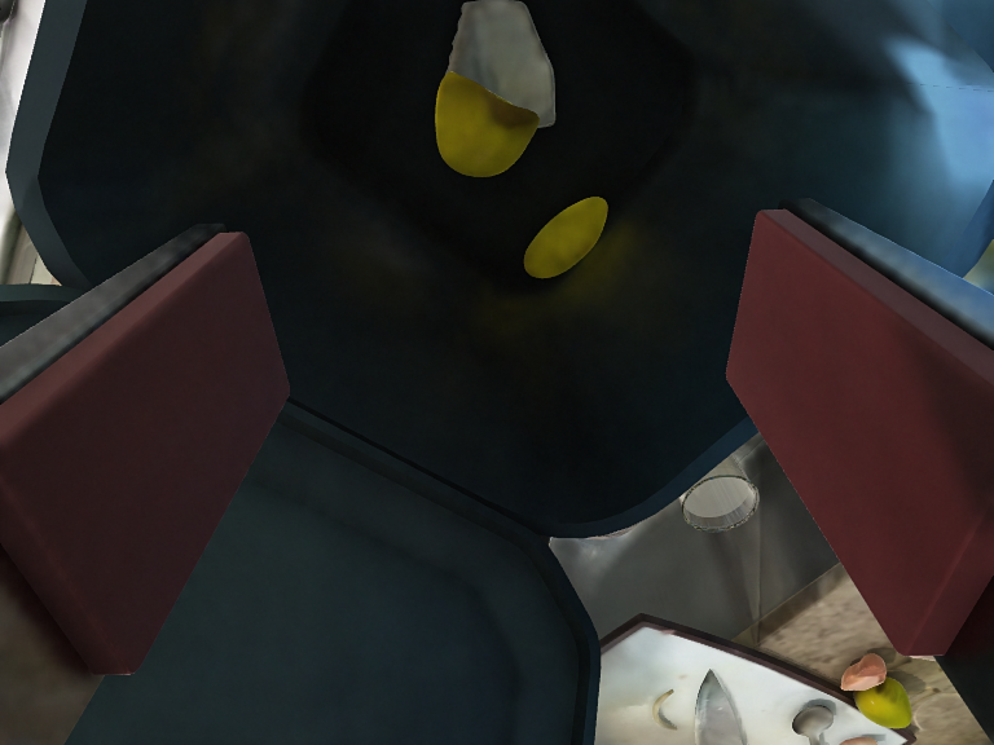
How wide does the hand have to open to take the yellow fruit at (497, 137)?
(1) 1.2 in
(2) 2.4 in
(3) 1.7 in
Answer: (3) 1.7 in
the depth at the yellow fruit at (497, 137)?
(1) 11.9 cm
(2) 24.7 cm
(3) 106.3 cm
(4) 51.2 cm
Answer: (2) 24.7 cm
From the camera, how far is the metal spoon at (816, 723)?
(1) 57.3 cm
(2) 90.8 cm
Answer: (1) 57.3 cm
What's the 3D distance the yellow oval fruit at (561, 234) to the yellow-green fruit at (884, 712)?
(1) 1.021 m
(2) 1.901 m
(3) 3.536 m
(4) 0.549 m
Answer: (4) 0.549 m
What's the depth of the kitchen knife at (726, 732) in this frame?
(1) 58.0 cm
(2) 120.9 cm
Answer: (1) 58.0 cm
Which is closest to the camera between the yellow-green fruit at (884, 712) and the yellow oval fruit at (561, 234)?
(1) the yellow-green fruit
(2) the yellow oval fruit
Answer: (2) the yellow oval fruit
